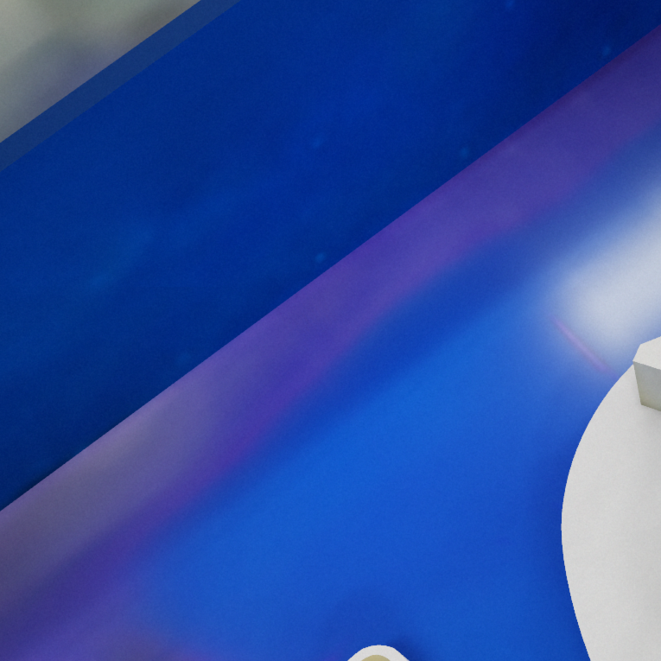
- Distance, the point at (165, 133) to the point at (419, 267)? Measure in cm.
- about 46 cm
- From the camera's point of view, is the point at (149, 580) or the point at (620, 501) farther away?
- the point at (149, 580)
- Can you tell how far the point at (107, 233) is from the camera? Measure in cm.
- about 126 cm
- The point at (165, 133) or the point at (570, 28), farther from camera?
- the point at (570, 28)
- Distance of the point at (231, 463) from the lens? Measure in cm.
- about 140 cm
- how far away is the point at (149, 580) from the point at (620, 501)
Measure in cm.
- about 68 cm
